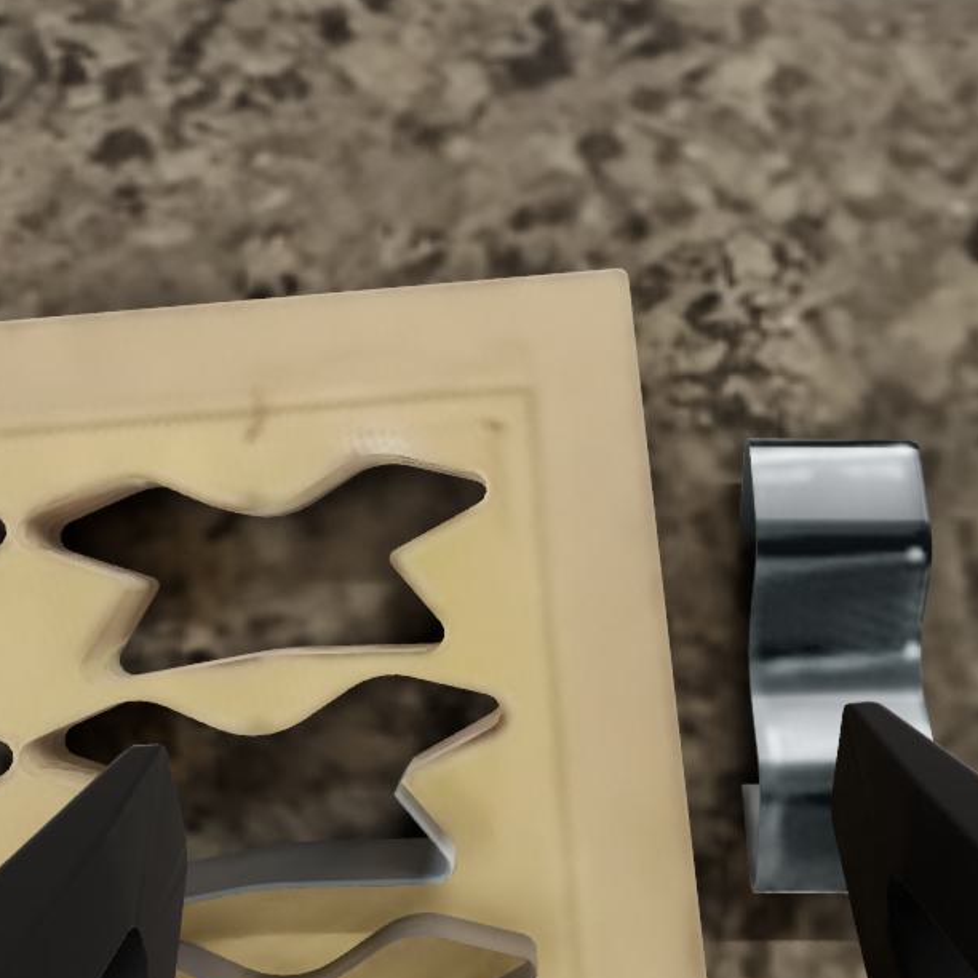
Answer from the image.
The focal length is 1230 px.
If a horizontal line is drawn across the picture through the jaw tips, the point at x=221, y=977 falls below it.
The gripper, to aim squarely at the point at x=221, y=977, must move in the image down.
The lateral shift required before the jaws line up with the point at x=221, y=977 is 3.4 cm to the left.
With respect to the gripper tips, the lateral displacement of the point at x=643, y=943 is 1.7 cm to the right.
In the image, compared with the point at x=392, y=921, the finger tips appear higher.
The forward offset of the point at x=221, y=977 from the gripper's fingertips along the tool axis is 1.7 cm.
